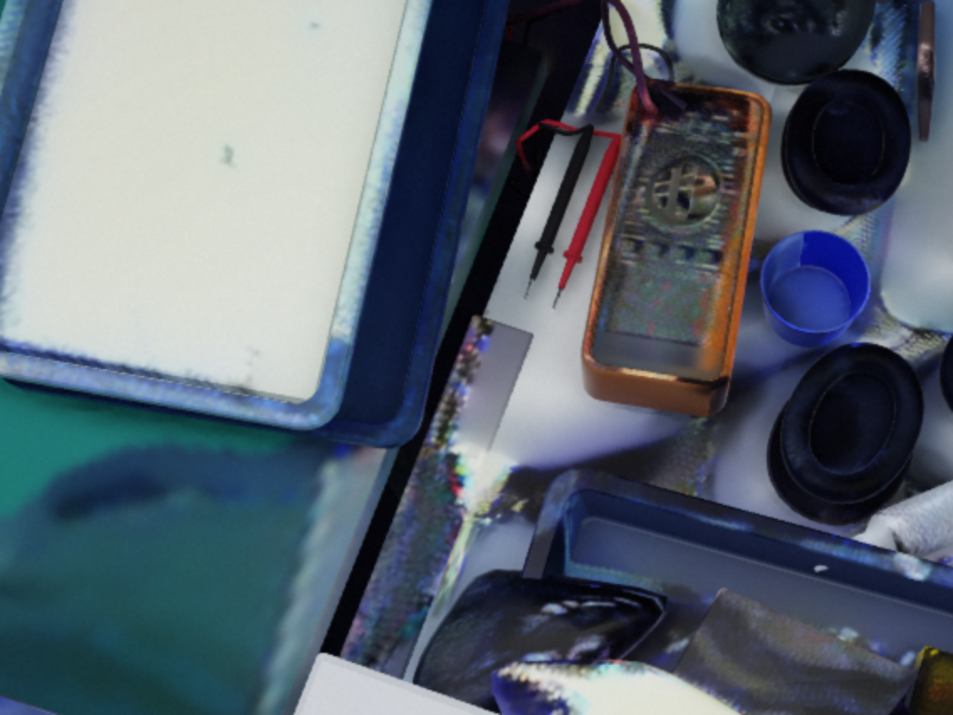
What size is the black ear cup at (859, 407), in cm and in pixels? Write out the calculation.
Real span ≈ 9.9 cm
Edge pixels: (815, 496), (889, 349)
Span in the image = √((889 - 815)² + (496 - 349)²) = 165 px
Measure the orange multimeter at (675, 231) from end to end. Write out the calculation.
Real span ≈ 20.7 cm
Edge pixels: (648, 407), (699, 85)
Span in the image = √((699 - 648)² + (407 - 85)²) = 326 px
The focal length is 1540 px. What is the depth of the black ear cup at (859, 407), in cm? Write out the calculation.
Distance = focal length · real span / span in the image = 1540 · 9.9 / 165 = 92.4 cm
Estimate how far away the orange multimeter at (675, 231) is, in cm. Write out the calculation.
Distance = focal length · real span / span in the image = 1540 · 20.7 / 326 = 97.8 cm
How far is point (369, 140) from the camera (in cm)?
93.8
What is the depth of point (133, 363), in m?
0.909
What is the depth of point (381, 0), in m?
0.959
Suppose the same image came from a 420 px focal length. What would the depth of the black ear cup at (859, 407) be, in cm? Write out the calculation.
Distance = focal length · real span / span in the image = 420 · 9.9 / 165 = 25.2 cm
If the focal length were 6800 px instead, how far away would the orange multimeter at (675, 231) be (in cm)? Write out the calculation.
Distance = focal length · real span / span in the image = 6800 · 20.7 / 326 = 431.8 cm
